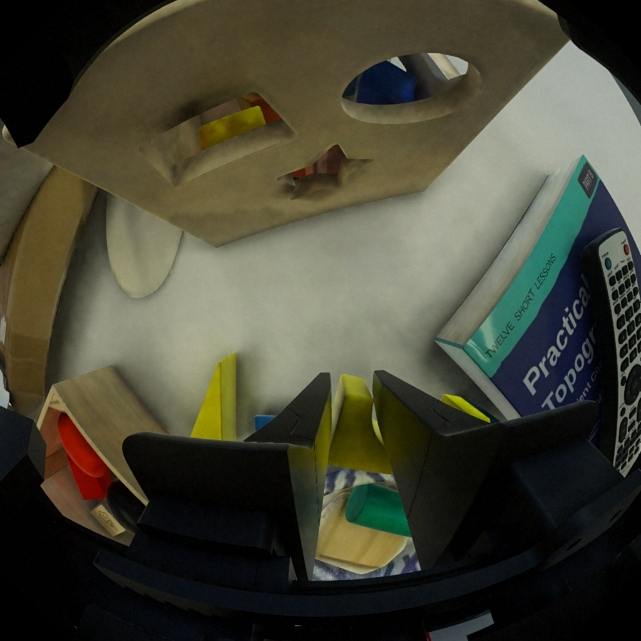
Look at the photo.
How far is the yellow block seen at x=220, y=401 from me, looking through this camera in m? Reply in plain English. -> I'd say 0.137 meters.
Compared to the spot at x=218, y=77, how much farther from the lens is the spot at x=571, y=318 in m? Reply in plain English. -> 0.079 meters more distance.
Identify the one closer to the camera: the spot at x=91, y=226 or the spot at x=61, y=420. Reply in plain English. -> The closer one is the spot at x=61, y=420.
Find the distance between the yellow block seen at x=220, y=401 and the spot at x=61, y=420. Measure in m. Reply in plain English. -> I get 0.121 meters.
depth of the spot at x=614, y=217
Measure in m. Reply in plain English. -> Roughly 0.113 meters from the viewpoint.
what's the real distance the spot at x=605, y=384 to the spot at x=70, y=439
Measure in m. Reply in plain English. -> 0.349 meters or so.
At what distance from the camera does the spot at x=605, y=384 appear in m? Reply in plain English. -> Approximately 0.113 meters.
